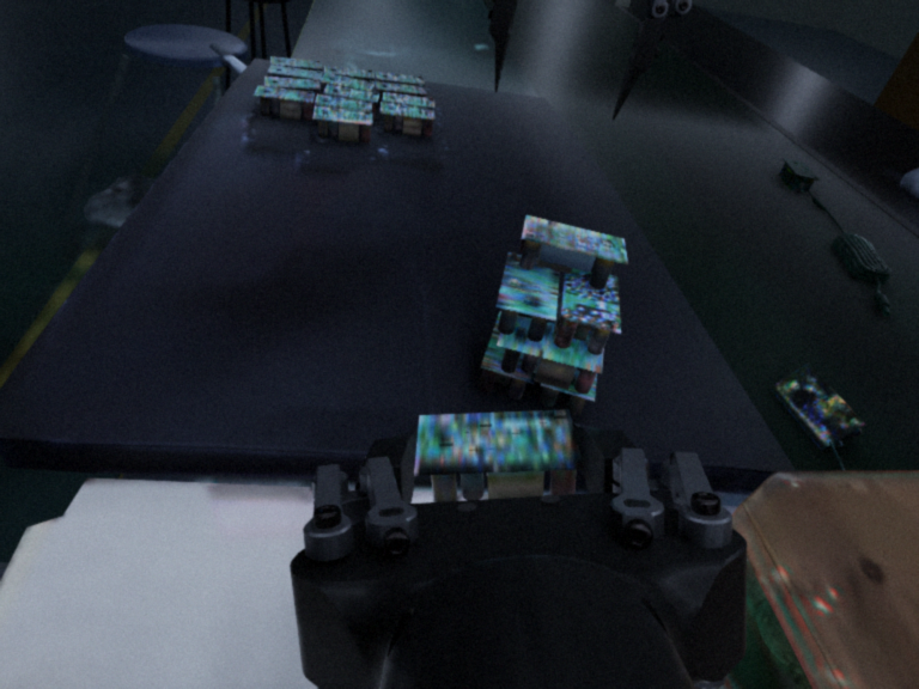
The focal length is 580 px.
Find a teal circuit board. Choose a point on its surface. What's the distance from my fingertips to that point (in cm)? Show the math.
Where the fingertips would meet: at (494, 432), depth ≈ 23.5 cm
Teal circuit board: at (506, 434), depth ≈ 22.4 cm
Ahead = object depth - fingertip depth = 22.4 - 23.5 = -1.1 cm
Right of the fingertips ≈ 0.4 cm
Down from the fingertips ≈ -0.1 cm
Total distance = √(ahead² + right² + down²) = √((-1.1)² + 0.4² + (-0.1)²) = 1.2 cm
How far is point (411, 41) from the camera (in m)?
1.056
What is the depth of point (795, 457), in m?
0.404
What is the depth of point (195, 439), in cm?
30.6
